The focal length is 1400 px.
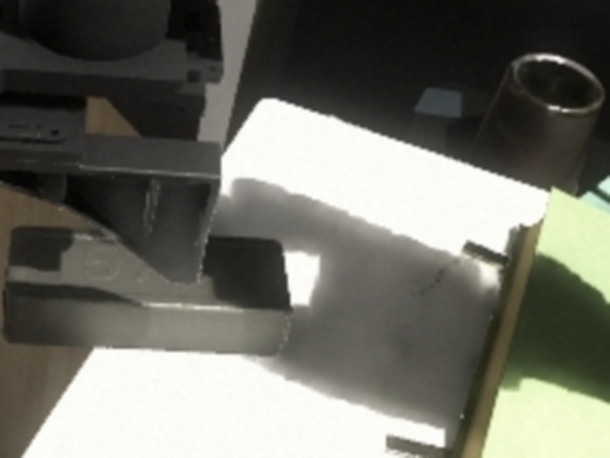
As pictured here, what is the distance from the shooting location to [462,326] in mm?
674

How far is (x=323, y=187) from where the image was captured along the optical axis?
0.734 metres

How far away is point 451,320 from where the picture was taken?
675 mm

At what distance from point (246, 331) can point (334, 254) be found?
0.299ft

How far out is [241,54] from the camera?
5.595ft

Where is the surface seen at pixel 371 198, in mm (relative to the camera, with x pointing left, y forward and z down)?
(-34, 735, -16)

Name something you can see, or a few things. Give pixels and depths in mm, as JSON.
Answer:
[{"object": "small white board", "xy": [384, 232], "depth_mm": 716}]

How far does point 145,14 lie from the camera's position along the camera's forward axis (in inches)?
20.10

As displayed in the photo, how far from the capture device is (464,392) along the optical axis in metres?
0.641

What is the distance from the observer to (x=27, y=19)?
1.694 feet

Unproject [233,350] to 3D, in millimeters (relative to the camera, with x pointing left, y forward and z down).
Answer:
(32, 628, 54)

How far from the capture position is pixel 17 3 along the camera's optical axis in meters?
0.534
